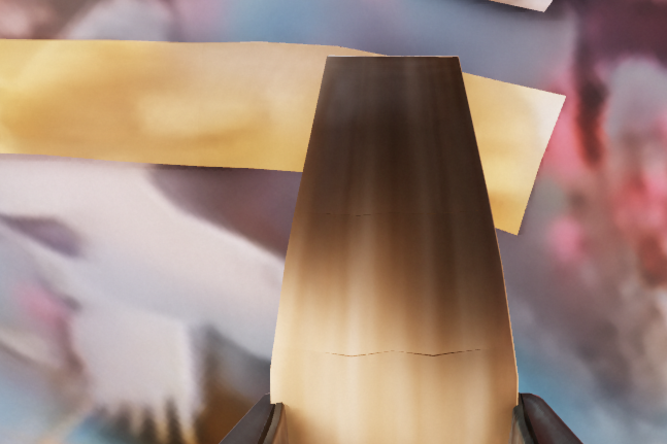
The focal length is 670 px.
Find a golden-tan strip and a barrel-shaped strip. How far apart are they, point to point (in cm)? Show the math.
Golden-tan strip: pixel (135, 90), depth ≈ 11.4 cm
Barrel-shaped strip: pixel (410, 405), depth ≈ 8.7 cm
Difference in the image plane ≈ 6.5 cm
Depth difference = 11.4 - 8.7 = 2.7 cm
Straight-line distance = √(difference in the image plane² + depth difference²) = √(6.5² + 2.7²) = 7.0 cm
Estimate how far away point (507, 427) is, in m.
0.090
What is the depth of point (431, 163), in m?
0.077
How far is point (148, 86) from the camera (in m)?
0.114
